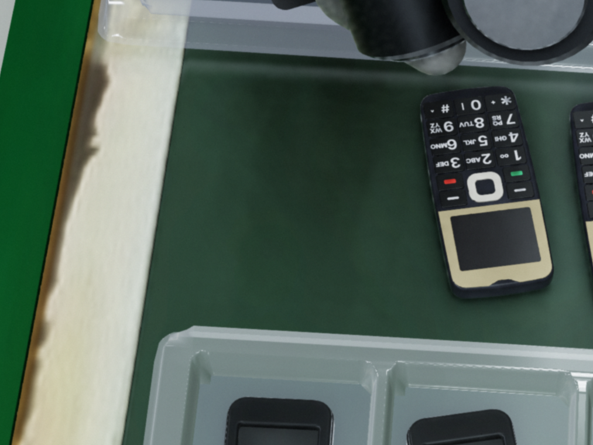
Prompt: Find the distance between the point at (178, 48) and the camera.
Response: ~125 cm.

Prompt: Depth reading at the point at (314, 72)?
Response: ~124 cm.

Prompt: Depth to the point at (574, 323), please.
Response: ~116 cm.

